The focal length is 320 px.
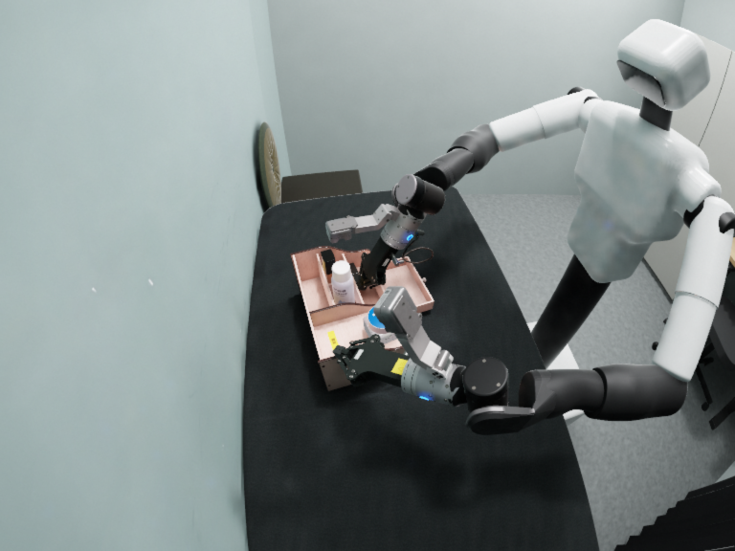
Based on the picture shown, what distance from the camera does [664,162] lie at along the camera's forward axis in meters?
0.340

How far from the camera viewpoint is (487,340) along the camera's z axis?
70.3 cm

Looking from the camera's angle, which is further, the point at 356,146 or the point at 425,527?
the point at 356,146

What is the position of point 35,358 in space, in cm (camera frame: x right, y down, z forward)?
(-26.0, 6.5, 14.5)

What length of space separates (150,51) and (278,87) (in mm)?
1523

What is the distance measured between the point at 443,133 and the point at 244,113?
1475mm

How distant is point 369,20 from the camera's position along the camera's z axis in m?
1.358

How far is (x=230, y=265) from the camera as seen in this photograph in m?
0.693

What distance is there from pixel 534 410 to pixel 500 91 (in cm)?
207.9

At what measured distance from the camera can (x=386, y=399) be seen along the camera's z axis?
0.618 m

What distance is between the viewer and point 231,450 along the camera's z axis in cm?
50.5

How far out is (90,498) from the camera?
15.2 centimetres

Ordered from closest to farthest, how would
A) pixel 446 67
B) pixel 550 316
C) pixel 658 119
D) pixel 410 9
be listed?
pixel 658 119, pixel 550 316, pixel 410 9, pixel 446 67

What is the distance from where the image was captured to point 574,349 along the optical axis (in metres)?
1.452

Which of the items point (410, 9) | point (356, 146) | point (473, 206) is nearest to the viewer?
point (410, 9)

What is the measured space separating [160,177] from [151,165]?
29 millimetres

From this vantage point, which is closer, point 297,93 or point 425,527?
point 425,527

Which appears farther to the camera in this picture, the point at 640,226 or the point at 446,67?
the point at 446,67

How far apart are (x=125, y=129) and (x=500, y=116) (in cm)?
219.2

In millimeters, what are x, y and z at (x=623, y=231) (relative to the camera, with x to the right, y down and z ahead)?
(499, -87, 475)

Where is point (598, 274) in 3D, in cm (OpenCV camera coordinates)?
(52.5, -0.3, 59.0)

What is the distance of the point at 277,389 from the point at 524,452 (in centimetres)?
53.7

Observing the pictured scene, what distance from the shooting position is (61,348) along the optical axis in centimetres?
17.8
